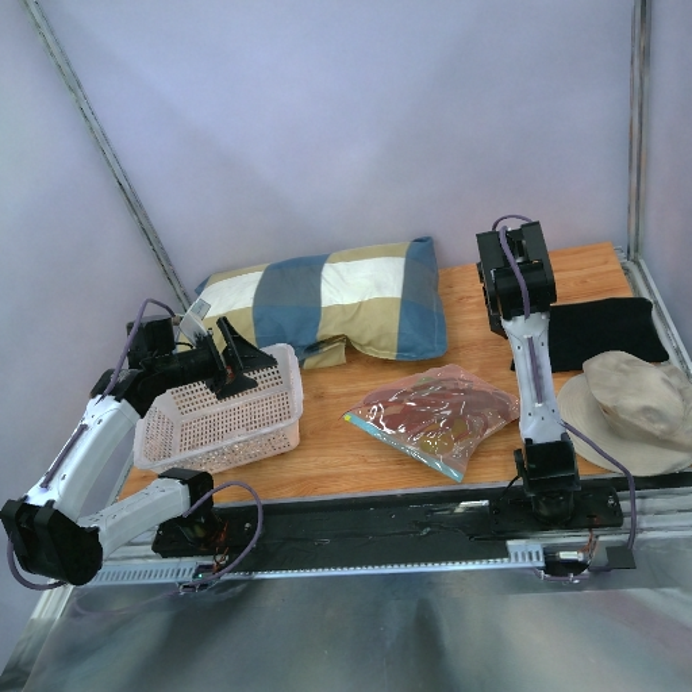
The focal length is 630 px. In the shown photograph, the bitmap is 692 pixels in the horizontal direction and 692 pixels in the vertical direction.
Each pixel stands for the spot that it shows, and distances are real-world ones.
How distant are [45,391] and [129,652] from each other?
1.719ft

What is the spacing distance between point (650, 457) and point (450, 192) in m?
0.780

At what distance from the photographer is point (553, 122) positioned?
1.388 m

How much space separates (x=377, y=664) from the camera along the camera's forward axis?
2.986ft

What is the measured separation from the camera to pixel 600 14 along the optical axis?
1.244 metres

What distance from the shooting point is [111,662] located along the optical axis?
1.021 meters

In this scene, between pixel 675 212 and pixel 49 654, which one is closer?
pixel 49 654

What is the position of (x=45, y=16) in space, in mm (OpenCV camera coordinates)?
(-643, -704, 1344)

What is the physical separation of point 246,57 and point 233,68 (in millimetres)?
40

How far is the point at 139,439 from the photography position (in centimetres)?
127.4

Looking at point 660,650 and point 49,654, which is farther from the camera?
point 49,654

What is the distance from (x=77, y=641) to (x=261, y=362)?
0.567 metres

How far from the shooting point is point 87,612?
43.63 inches

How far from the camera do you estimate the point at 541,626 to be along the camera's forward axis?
35.12 inches

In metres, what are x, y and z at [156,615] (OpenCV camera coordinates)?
(-0.323, 0.458, 1.068)

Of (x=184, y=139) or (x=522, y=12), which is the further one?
(x=184, y=139)

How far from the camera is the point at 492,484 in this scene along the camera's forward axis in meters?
1.111

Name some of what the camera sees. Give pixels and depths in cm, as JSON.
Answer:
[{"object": "plastic zip bag", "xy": [454, 404], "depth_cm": 112.8}, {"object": "plastic basket", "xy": [168, 403], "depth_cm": 142.4}]
